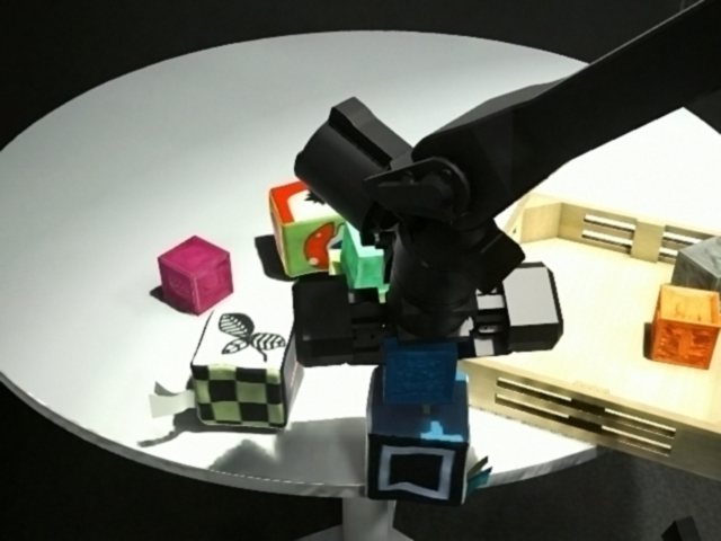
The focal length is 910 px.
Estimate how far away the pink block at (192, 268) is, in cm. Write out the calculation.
True size ≈ 7.4 cm
Edge pixels: (178, 244), (215, 305)
Size in the image = √((215 − 178)² + (305 − 244)²) = 71 px
Depth = focal length × true size / size in the image = 910 × 7.4 / 71 = 94.8 cm
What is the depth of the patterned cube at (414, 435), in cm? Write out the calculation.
True size ≈ 8.0 cm
Edge pixels: (366, 433), (470, 439)
Size in the image = √((470 − 366)² + (439 − 433)²) = 104 px
Depth = focal length × true size / size in the image = 910 × 8.0 / 104 = 70.0 cm
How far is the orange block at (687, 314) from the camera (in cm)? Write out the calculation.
True size ≈ 7.4 cm
Edge pixels: (679, 364), (692, 288)
Size in the image = √((692 − 679)² + (364 − 288)²) = 77 px
Depth = focal length × true size / size in the image = 910 × 7.4 / 77 = 87.5 cm
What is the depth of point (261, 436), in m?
0.803
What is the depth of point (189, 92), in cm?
137.6
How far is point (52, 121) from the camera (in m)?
1.305
